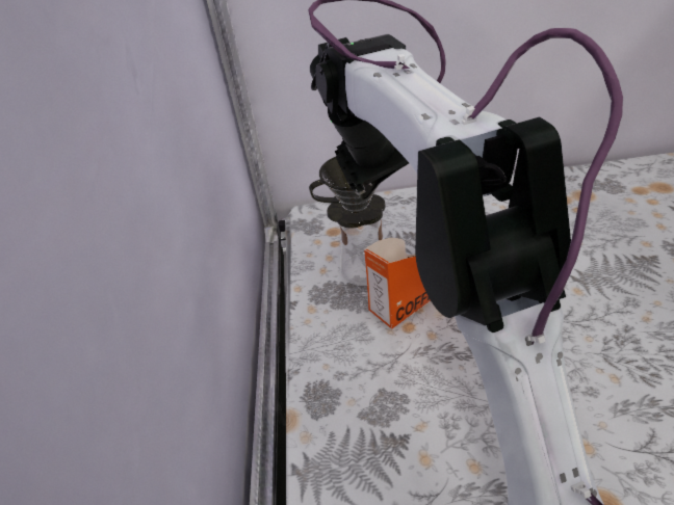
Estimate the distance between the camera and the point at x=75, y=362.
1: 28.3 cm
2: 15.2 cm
1
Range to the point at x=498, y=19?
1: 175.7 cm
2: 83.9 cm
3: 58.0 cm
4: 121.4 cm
2
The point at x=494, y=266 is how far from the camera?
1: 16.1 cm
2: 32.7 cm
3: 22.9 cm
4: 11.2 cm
2
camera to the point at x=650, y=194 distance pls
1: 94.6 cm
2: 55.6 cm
1
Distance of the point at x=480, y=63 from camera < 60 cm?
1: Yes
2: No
2
